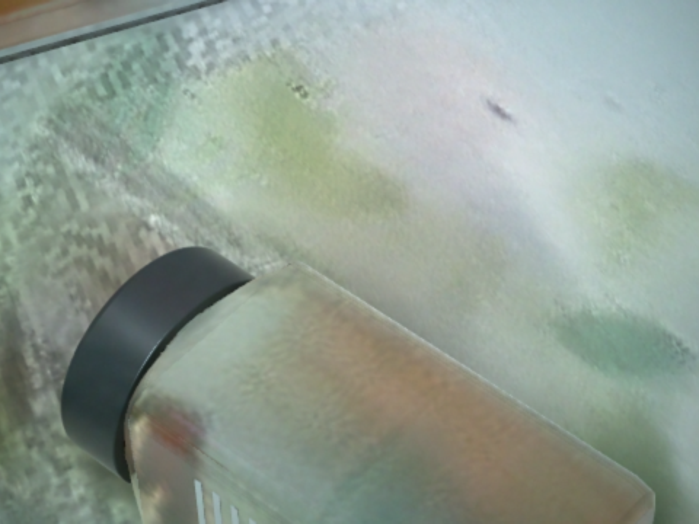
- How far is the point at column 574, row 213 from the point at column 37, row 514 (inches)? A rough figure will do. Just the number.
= 5
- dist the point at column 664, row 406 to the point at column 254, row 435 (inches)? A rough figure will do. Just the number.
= 4
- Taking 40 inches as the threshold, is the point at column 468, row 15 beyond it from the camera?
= no
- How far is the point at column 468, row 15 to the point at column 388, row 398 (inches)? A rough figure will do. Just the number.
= 6
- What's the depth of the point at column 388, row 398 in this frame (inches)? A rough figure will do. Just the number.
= 15
